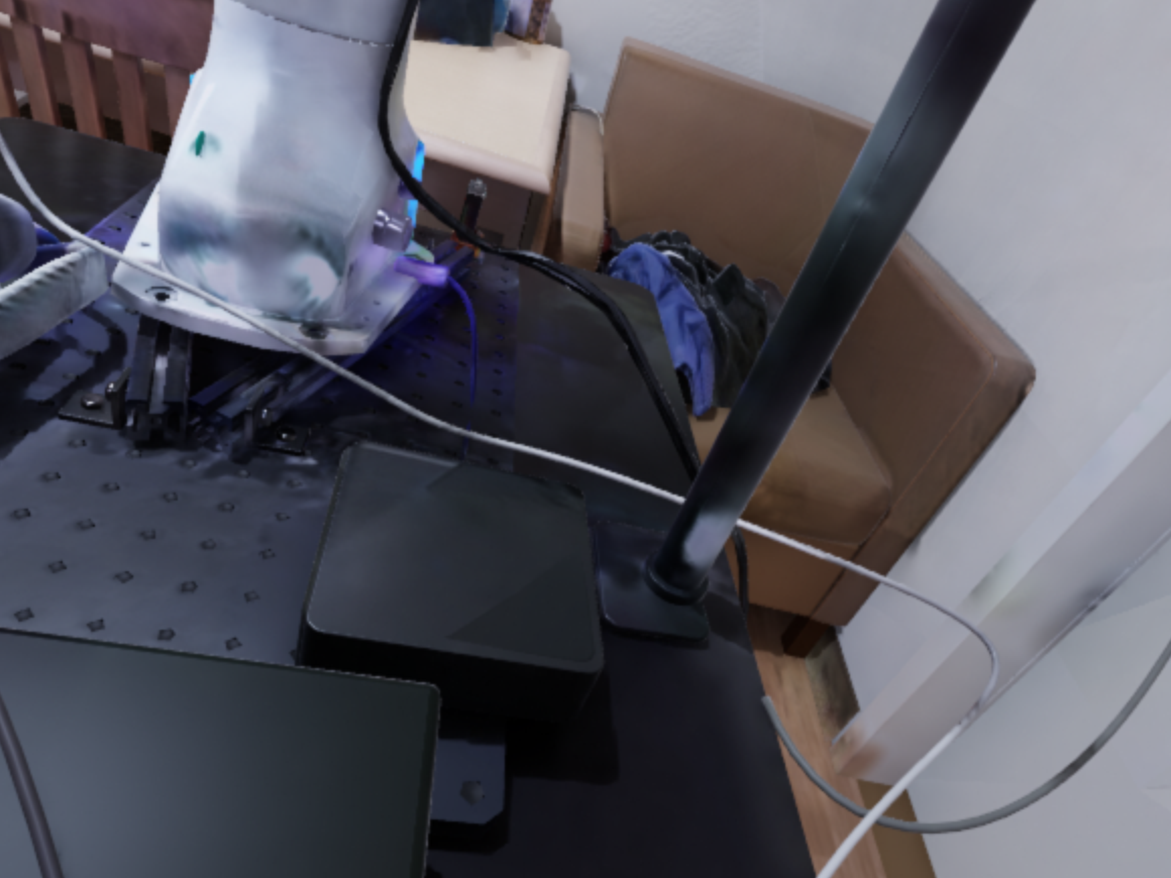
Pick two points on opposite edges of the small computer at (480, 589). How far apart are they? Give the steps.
Real span ≈ 11.8 cm
Edge pixels: (316, 555), (597, 614)
Apparent span = sqrt((597 - 316)^2 + (614 - 555)^2) = 287 px
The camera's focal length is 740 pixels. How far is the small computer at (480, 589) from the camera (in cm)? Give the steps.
Depth = focal length * real span / apparent span = 740 * 11.8 / 287 = 30.4 cm
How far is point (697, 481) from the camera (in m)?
0.37
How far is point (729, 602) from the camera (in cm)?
42.5
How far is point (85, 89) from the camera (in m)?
0.71
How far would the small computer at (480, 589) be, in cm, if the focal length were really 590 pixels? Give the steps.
Depth = focal length * real span / apparent span = 590 * 11.8 / 287 = 24.3 cm
